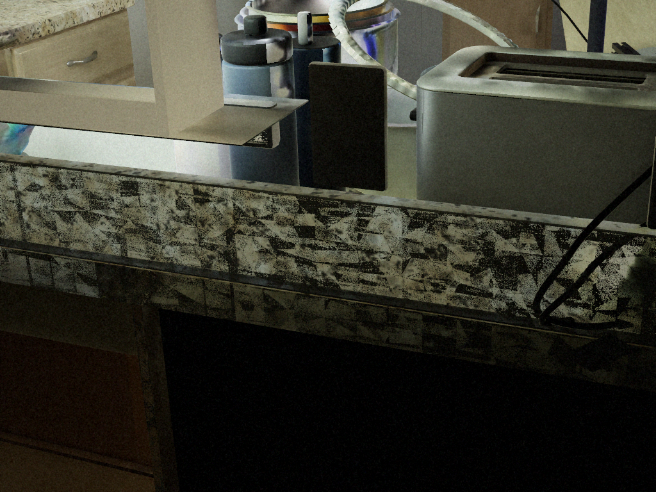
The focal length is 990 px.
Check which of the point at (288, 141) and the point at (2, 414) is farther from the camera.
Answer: The more distant is the point at (2, 414).
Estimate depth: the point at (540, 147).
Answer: Around 908 mm.
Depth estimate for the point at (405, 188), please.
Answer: 1172 mm, roughly.
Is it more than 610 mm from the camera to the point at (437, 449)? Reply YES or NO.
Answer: YES
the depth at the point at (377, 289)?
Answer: Roughly 933 mm from the viewpoint.
